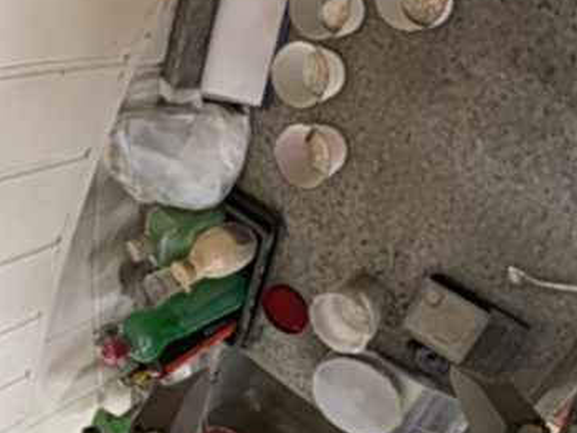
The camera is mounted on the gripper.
Looking through the camera, the white plastic bag at pixel (202, 174) is about 58.5 cm away.
In camera coordinates, the cream soap bottle at pixel (220, 242) has a depth of 59.6 cm.
The actual distance between the small scale at pixel (442, 324) and the spot at (488, 412) is close to 38.8 cm.
The distance between the lens and the small scale at pixel (442, 324) is 49.1 cm.
Relative to the camera, the white notepad at pixel (228, 65) sits at a depth of 56.0 cm.
From where the picture was taken, the spot at (47, 409) is about 71.3 cm away.
Checking the spot at (220, 129) against the spot at (422, 147), the farther from the camera turns out to be the spot at (220, 129).
